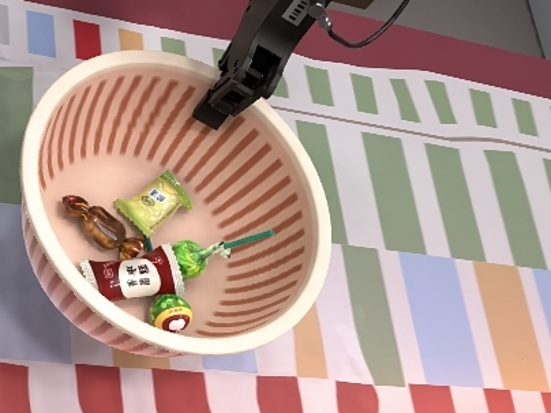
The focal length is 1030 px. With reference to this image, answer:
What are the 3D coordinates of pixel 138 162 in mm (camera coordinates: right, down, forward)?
(-89, -29, 670)

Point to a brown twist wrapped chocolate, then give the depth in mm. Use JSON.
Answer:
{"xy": [128, 250], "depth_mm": 626}

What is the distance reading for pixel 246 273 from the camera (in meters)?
0.66

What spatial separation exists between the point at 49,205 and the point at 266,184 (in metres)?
0.14

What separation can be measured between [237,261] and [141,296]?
76mm

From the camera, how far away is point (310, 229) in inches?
24.64

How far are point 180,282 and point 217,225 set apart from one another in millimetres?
63

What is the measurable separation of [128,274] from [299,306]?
10.4 cm

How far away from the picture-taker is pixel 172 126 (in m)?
0.66

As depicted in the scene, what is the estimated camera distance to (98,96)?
61.7 centimetres

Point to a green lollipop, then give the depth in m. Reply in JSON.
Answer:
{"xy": [198, 258], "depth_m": 0.637}

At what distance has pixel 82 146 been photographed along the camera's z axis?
2.107ft

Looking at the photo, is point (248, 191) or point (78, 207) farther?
point (248, 191)

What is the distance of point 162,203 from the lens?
65.3 centimetres

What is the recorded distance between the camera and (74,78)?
22.78 inches

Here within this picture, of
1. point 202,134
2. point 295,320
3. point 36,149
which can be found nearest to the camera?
point 36,149

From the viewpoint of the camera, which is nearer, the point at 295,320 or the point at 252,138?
the point at 295,320

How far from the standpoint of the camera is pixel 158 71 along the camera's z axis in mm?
623

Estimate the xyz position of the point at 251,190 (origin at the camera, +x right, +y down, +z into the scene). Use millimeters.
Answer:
(-16, -10, 666)
